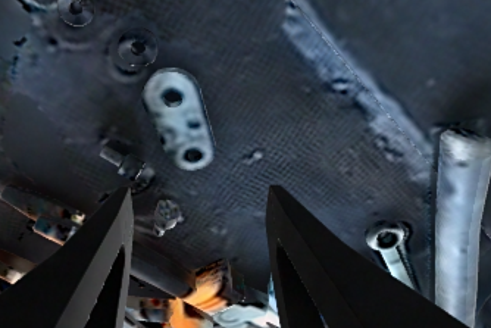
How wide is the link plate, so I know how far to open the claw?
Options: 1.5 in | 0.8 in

0.8 in

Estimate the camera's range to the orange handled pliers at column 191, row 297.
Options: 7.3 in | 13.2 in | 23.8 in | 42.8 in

7.3 in

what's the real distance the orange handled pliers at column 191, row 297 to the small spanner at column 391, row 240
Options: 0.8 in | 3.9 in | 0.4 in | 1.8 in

3.9 in

